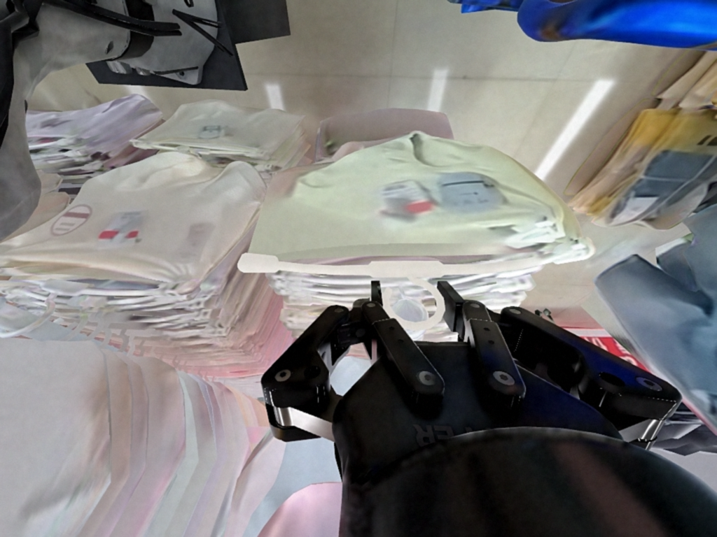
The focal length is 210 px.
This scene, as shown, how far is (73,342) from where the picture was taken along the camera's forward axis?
0.23 metres

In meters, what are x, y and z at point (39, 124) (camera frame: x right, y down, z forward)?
(-0.734, -0.331, 0.486)

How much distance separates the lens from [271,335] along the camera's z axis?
0.46 metres

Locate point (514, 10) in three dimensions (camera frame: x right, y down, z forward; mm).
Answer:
(210, -347, 283)

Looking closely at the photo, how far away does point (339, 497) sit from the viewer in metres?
0.14

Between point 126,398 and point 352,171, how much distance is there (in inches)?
14.08

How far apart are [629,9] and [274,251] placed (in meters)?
0.32

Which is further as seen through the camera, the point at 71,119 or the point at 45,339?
the point at 71,119

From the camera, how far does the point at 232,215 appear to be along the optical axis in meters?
0.31

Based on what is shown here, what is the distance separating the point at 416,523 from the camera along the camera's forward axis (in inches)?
1.19

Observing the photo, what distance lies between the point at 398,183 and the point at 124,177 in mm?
445

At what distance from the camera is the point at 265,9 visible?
521 millimetres

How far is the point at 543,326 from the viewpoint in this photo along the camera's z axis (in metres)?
0.10

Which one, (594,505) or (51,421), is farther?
(51,421)

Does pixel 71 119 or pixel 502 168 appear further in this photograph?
pixel 71 119

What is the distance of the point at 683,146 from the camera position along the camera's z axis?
2.419ft

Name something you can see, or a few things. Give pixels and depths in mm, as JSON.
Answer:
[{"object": "pale green garment", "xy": [366, 210], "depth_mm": 219}]

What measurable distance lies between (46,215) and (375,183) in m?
0.62
